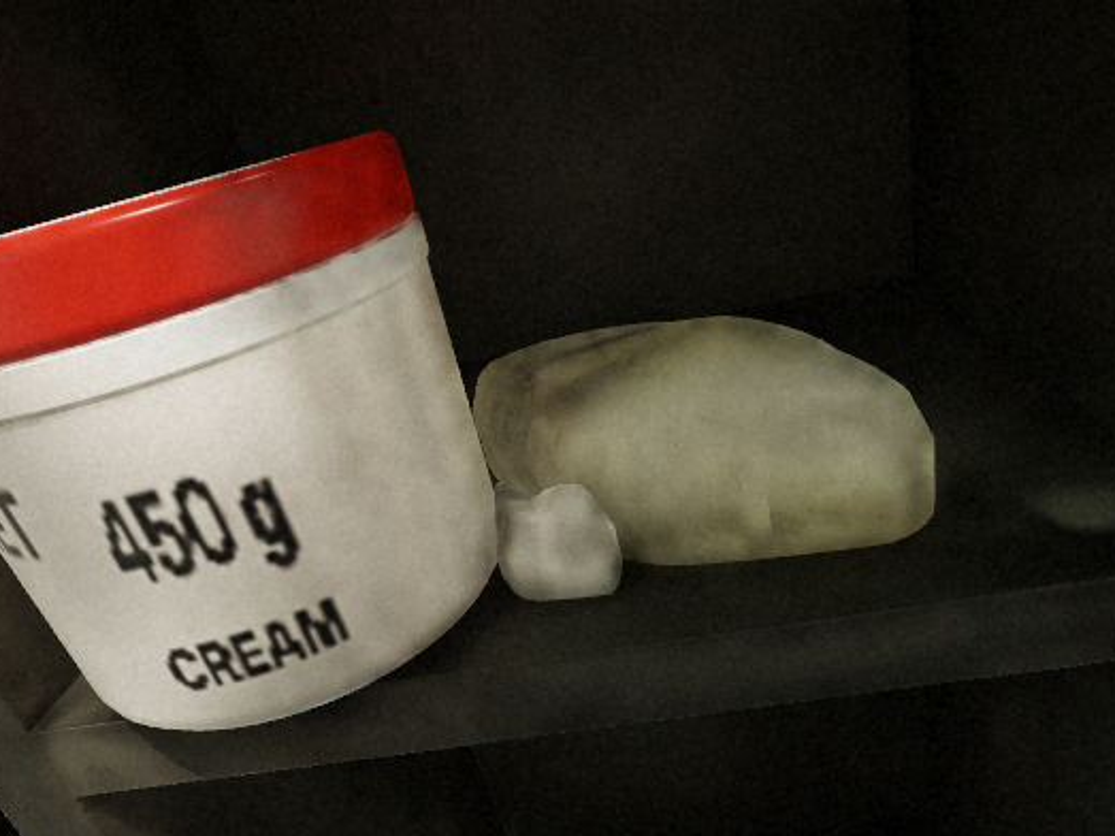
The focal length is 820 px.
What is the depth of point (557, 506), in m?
0.169
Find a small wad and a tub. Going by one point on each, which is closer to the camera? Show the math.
Small wad: pixel (531, 559), depth ≈ 16.8 cm
Tub: pixel (288, 314), depth ≈ 12.6 cm
Compare the depths: 12.6 < 16.8
Closer to the camera: tub
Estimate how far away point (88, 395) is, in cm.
11.8
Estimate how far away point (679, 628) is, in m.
0.155
